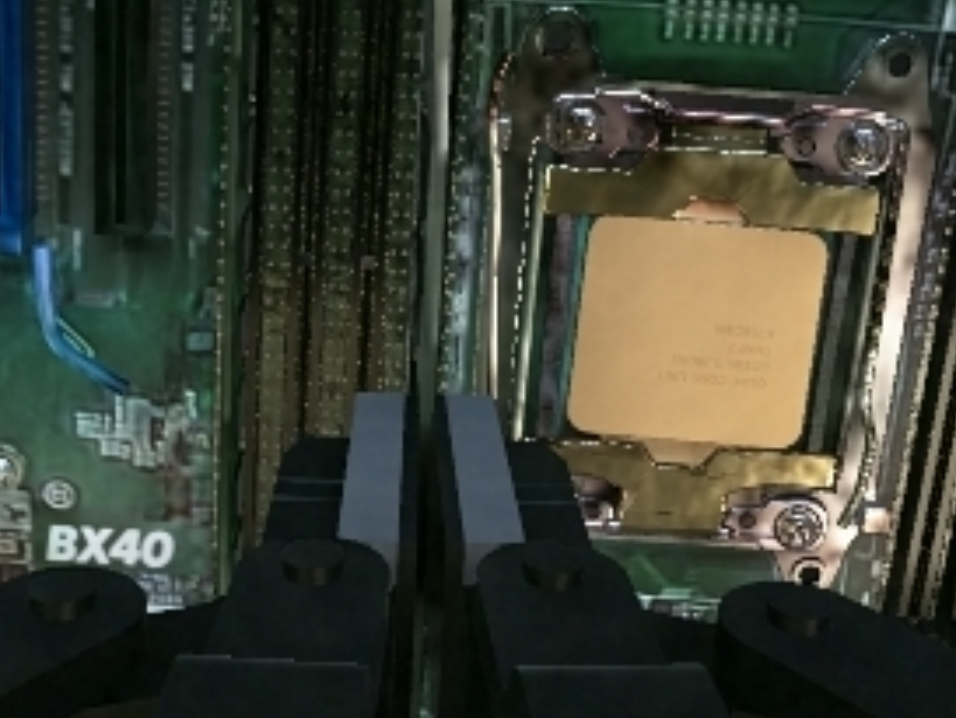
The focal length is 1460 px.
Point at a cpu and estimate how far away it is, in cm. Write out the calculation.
Location: (688, 369)
Endpoints: (677, 462), (709, 199)
Span in the image = √((709 − 677)² + (462 − 199)²) = 265 px
Actual span ≈ 4.9 cm
Distance from the camera = focal length × actual span / span in the image = 1460 × 4.9 / 265 = 27.0 cm
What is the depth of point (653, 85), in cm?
24.5
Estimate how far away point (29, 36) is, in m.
0.24
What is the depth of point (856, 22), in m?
0.25
